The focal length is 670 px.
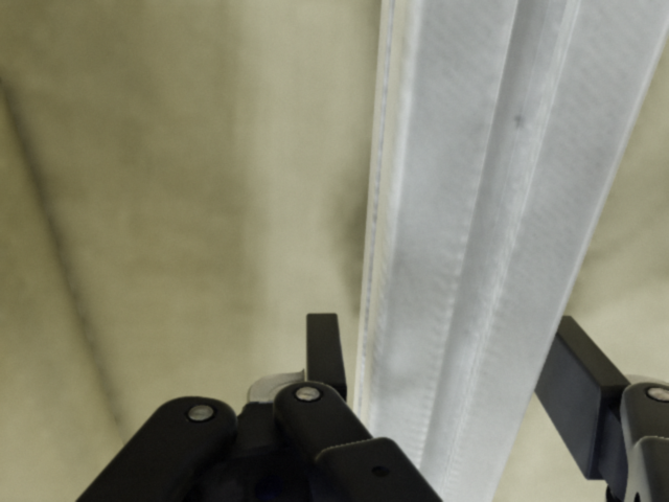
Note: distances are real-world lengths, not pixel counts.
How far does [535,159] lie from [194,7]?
0.227 ft

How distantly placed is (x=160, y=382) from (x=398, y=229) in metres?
0.120

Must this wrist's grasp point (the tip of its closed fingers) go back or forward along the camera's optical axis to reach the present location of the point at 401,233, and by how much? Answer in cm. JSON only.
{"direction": "back", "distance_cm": 5.3}

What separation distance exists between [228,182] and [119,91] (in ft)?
0.101

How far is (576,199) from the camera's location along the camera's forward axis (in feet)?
0.368

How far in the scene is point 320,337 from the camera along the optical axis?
0.489 ft

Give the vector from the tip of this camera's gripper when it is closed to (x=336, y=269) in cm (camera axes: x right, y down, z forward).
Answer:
(-2.5, -1.9, 0.5)

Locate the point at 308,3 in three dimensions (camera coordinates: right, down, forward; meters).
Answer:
(-0.005, -0.047, 0.127)

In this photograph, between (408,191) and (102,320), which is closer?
(408,191)

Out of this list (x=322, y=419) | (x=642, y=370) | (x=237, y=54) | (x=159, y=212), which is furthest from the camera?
(x=642, y=370)

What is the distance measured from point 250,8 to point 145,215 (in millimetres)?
58

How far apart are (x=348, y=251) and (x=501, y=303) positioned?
0.051m

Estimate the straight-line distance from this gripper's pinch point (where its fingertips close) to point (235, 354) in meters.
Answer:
0.061

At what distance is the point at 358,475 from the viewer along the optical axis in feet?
0.300

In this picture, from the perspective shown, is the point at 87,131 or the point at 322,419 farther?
the point at 87,131

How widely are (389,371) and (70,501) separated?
9.9 centimetres

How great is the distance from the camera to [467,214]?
11.4 centimetres

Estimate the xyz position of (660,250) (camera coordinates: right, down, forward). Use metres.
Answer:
(0.083, 0.000, 0.173)

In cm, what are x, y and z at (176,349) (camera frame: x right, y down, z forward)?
(-4.6, 2.9, 19.6)

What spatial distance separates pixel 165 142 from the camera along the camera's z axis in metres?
0.148

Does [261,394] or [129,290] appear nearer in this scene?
[261,394]

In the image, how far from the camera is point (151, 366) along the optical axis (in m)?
0.202

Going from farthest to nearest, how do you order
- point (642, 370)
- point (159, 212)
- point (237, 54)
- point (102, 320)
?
point (642, 370)
point (102, 320)
point (159, 212)
point (237, 54)

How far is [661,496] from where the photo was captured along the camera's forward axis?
0.291ft

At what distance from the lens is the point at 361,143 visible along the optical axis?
0.149m

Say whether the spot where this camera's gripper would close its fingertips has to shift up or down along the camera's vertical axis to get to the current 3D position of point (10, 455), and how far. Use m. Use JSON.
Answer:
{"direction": "down", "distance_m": 0.020}

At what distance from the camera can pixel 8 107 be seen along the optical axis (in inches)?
5.52
